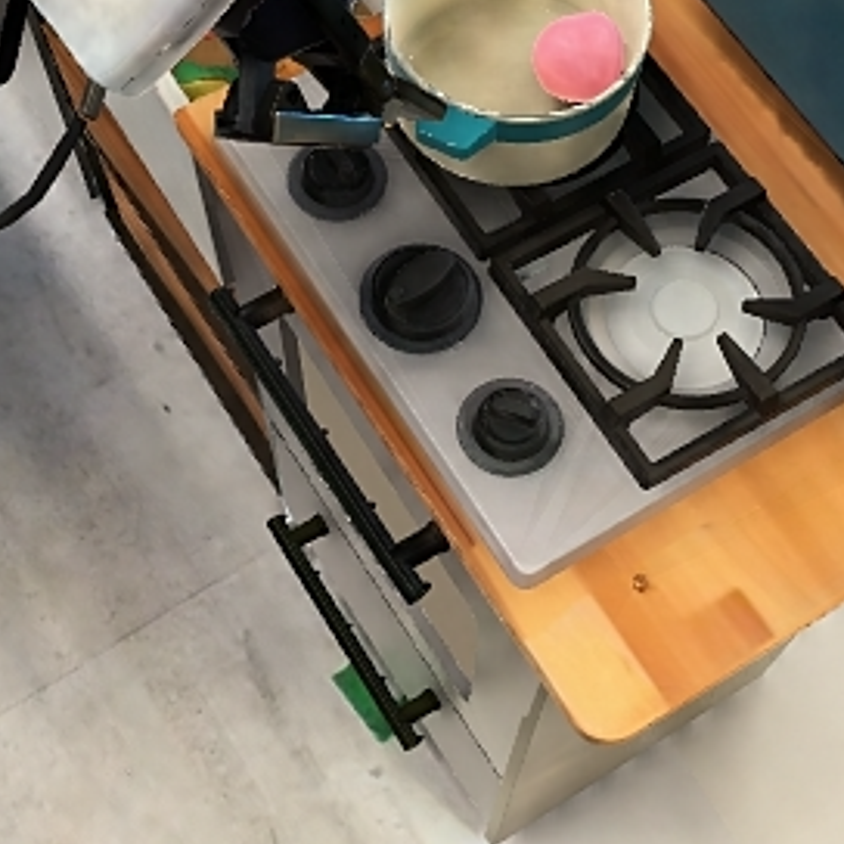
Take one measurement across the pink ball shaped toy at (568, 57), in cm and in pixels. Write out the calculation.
True size ≈ 4.2 cm
Endpoints: (534, 57), (622, 57)
Size in pixels = 622 − 534 = 88 px
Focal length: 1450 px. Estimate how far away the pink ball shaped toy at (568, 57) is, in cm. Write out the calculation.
Depth = focal length × true size / size in pixels = 1450 × 4.2 / 88 = 69.2 cm
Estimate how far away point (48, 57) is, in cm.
115.7
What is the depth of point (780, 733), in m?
1.218
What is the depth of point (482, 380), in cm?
68.0
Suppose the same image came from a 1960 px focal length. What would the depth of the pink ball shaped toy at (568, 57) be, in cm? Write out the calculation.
Depth = focal length × true size / size in pixels = 1960 × 4.2 / 88 = 93.5 cm
